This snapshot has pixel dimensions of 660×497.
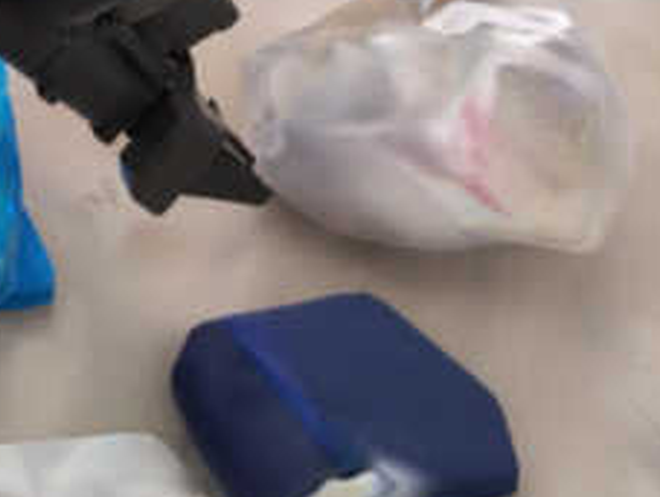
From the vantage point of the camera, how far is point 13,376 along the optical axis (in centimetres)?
304.9

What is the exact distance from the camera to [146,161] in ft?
9.478

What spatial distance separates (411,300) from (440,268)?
0.033 m

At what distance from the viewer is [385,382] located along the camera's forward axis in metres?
3.012

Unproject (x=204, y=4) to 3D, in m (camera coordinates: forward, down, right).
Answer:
(2.929, -0.135, -0.069)

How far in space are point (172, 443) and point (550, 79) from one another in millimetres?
302

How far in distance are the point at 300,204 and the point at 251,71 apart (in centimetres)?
10.1

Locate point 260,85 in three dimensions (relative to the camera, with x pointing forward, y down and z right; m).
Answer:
(3.148, -0.097, -0.041)

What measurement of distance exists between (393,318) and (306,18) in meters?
0.301

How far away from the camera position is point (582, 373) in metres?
3.079

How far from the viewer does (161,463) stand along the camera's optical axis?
9.789 feet

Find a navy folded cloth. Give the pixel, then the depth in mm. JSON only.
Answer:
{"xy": [263, 422], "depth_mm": 2988}

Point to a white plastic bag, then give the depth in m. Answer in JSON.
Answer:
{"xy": [455, 100], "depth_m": 3.073}

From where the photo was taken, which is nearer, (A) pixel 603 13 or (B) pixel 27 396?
(B) pixel 27 396

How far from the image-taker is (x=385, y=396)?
9.853 feet

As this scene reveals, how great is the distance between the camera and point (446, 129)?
120.68 inches

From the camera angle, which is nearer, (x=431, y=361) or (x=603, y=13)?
(x=431, y=361)

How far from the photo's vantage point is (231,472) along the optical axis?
2.971 metres
